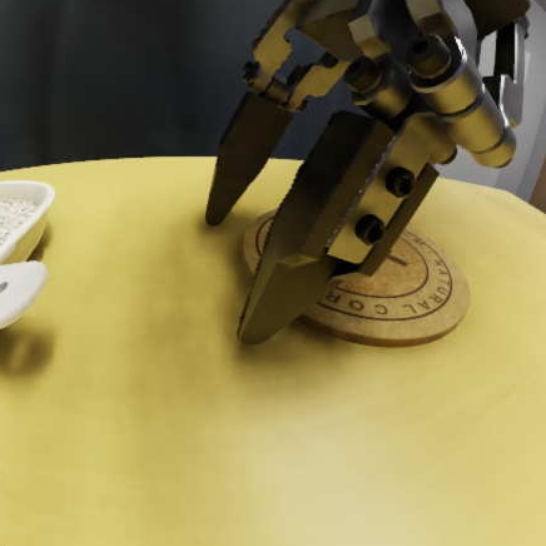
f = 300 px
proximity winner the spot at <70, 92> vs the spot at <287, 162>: The spot at <287, 162>.
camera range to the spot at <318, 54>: 24 inches.
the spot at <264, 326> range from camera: 3 inches.
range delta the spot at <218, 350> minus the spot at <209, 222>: -2 inches.
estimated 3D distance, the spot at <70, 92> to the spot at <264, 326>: 25 inches.
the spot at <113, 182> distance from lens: 7 inches.
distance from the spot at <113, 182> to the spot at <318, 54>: 28 inches.
